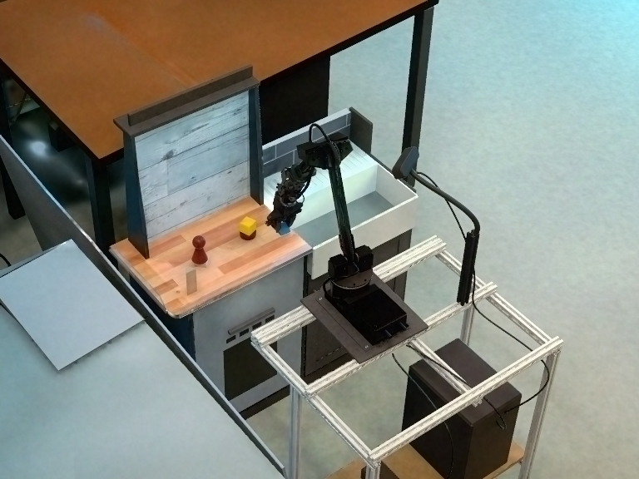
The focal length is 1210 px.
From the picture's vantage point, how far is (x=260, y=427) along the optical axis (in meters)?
3.21

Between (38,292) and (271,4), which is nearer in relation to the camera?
(38,292)

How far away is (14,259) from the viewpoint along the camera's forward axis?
3.64 meters

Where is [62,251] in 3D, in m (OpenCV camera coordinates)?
(-0.561, 0.026, 2.641)

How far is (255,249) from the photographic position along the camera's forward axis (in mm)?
2925

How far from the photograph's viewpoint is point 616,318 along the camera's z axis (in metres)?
3.54

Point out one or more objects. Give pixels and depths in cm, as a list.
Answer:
- dark red pawn [199,259]: 285.2 cm
- light grey slab [66,333]: 246.5 cm

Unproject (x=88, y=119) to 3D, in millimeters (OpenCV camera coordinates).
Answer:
(-573, -298, 2996)

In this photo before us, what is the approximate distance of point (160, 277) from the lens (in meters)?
2.84

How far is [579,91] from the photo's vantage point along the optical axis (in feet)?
14.33

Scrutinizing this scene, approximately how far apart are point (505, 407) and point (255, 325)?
25.93 inches

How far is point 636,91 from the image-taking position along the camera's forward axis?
4383 millimetres

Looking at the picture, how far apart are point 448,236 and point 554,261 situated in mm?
334

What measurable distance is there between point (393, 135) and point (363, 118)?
39.37 inches

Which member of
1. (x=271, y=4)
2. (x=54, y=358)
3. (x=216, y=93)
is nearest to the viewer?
(x=54, y=358)

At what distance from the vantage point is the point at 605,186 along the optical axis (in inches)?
156.67

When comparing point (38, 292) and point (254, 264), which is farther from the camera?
point (254, 264)

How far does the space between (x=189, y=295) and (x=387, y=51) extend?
6.536ft
